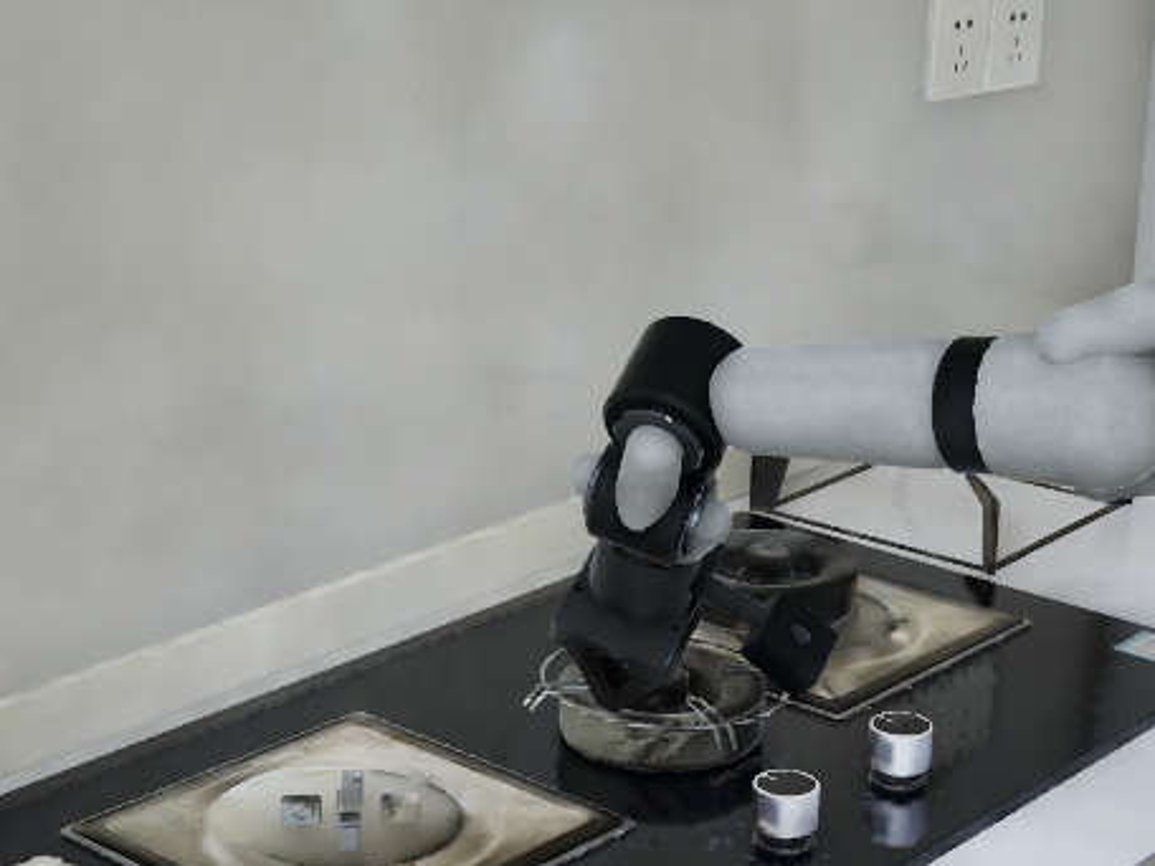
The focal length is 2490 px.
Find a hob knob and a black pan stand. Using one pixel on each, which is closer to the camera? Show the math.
Hob knob: at (887, 730), depth: about 144.8 cm
Black pan stand: at (761, 484), depth: about 195.1 cm
Compare the depths: 144.8 < 195.1
Closer: hob knob
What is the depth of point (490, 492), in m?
1.764
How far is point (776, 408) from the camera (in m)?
1.177
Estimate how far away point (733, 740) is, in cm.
143.6
